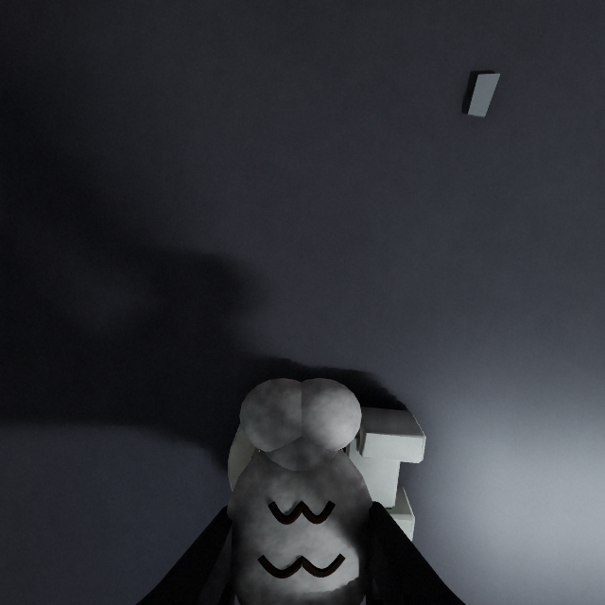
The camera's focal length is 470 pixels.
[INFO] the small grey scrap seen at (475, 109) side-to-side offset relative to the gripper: right: 4.4cm
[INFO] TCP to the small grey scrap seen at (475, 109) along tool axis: 4.9cm
